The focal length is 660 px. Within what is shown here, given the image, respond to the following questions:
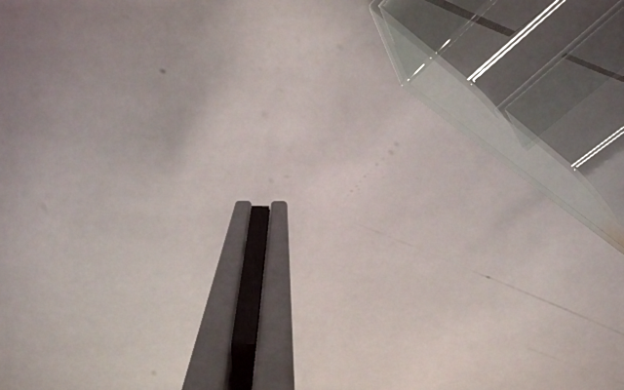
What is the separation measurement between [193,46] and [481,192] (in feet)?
0.393

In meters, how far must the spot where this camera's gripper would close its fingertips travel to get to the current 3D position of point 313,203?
0.063

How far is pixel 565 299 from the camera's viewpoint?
0.981 ft

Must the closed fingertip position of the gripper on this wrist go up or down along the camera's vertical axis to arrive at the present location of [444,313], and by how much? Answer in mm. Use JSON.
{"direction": "down", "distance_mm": 39}

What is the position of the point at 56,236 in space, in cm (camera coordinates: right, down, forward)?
(-9.1, 1.5, 23.4)

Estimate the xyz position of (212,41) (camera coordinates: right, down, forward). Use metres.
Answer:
(-0.029, -0.044, 0.191)

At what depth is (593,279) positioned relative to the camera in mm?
291

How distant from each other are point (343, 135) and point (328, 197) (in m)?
0.028

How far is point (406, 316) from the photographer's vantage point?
0.959ft

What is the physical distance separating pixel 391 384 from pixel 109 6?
0.229 m

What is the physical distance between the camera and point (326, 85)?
0.676 ft

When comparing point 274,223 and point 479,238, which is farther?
point 479,238

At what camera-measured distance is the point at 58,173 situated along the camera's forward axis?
0.707 ft

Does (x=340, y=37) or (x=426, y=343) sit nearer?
(x=340, y=37)

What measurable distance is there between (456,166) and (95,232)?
5.17 inches

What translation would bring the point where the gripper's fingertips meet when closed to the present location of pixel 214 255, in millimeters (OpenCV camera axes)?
(-24, 9, 73)

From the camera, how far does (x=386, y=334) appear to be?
0.300 meters

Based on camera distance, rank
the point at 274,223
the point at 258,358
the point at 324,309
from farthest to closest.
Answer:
1. the point at 324,309
2. the point at 274,223
3. the point at 258,358

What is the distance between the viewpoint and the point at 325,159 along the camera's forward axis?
0.741 feet

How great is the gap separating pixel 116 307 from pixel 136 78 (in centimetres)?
10.8

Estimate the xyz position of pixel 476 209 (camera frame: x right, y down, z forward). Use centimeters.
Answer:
(6.3, 0.5, 25.2)

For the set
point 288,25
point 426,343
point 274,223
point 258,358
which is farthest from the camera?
point 426,343

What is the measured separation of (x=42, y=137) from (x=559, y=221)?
19.3 centimetres

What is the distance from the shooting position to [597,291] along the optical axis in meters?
0.298

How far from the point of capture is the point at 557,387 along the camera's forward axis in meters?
0.352

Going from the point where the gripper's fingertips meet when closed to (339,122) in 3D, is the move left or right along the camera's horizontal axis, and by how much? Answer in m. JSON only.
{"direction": "right", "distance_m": 0.022}

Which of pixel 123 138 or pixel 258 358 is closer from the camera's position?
pixel 258 358
